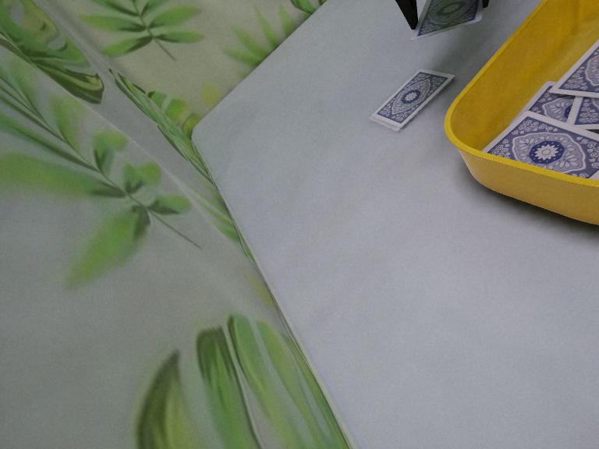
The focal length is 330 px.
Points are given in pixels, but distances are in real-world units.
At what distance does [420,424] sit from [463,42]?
0.423 m

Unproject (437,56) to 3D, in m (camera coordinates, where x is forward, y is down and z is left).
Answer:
(0.423, -0.214, -0.175)

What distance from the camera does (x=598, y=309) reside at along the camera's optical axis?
20.6cm

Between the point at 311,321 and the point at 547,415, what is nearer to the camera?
the point at 547,415

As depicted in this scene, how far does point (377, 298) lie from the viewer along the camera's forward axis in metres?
0.290

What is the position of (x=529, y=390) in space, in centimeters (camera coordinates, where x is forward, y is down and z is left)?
(20.3, 10.2, -14.0)

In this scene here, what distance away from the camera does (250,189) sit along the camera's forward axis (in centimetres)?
49.2

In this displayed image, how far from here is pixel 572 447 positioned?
18.1cm

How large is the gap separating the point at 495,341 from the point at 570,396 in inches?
1.80

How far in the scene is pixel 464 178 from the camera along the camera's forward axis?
307 millimetres

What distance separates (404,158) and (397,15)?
1.051 ft

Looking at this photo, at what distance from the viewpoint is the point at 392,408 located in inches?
9.35

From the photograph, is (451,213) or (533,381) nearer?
(533,381)

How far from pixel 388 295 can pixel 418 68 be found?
0.311m

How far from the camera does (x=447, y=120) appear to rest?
0.897 ft

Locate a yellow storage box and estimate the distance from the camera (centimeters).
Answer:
(547,54), 31.0 centimeters

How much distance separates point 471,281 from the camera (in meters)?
0.255
